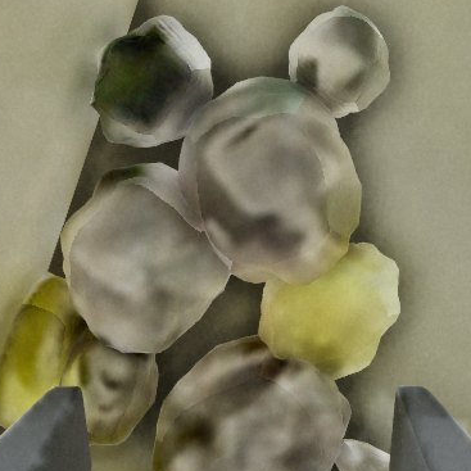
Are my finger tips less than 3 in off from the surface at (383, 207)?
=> Nope.
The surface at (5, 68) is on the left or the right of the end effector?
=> Left.
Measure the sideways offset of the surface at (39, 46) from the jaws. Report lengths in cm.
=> Left 3.4 cm.
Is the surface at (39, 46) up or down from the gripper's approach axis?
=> Up.
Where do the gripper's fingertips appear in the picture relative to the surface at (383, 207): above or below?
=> Below.
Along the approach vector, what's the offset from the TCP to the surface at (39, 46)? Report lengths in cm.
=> 6.7 cm.
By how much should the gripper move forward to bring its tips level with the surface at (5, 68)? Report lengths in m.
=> 0.056 m.
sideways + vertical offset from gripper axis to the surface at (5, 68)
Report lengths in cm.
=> Left 3.7 cm; up 1.8 cm.
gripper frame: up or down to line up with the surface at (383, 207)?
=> Down.
